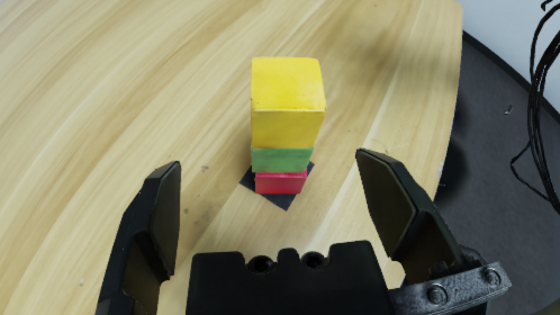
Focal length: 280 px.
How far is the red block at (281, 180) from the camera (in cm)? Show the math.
Actual size ~ 3.9 cm
Opposite edges: (255, 180), (305, 180)
Size in pixels = 305 - 255 = 50 px
Distance = focal length * actual size / size in pixels = 280 * 3.9 / 50 = 21.8 cm
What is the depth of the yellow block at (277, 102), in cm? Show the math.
Actual size ~ 3.8 cm
Opposite edges: (250, 102), (326, 102)
Size in pixels = 326 - 250 = 76 px
Distance = focal length * actual size / size in pixels = 280 * 3.8 / 76 = 14.0 cm
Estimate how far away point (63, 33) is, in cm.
35.3
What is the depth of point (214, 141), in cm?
26.0
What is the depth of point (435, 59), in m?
0.310
